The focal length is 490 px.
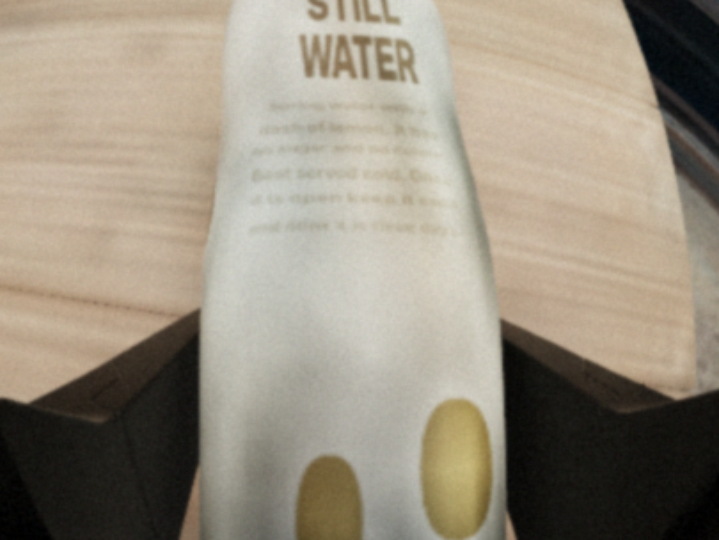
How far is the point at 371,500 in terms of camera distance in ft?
0.214

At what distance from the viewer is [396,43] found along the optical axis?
3.89 inches

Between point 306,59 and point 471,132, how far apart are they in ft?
0.415

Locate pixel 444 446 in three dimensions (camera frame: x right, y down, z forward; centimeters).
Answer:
(1.3, 2.6, 7.0)

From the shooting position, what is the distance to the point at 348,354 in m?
0.072

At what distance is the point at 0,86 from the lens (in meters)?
0.191

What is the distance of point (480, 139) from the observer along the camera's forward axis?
20.4 centimetres

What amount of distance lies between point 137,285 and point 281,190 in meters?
0.107

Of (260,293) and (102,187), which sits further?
(102,187)

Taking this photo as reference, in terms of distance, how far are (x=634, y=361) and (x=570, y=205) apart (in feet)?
0.232

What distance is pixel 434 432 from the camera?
0.230 feet

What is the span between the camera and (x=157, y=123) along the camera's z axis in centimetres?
18.9

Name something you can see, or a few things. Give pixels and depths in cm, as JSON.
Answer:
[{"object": "water bottle", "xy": [348, 277], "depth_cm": 7.7}]

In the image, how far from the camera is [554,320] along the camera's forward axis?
17.9 centimetres

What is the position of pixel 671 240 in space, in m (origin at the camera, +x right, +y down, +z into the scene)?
(0.150, -0.017, 0.202)

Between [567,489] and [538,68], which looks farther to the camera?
[538,68]

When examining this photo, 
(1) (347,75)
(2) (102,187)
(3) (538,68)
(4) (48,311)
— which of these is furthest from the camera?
(3) (538,68)

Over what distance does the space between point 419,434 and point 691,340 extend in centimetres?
18.4
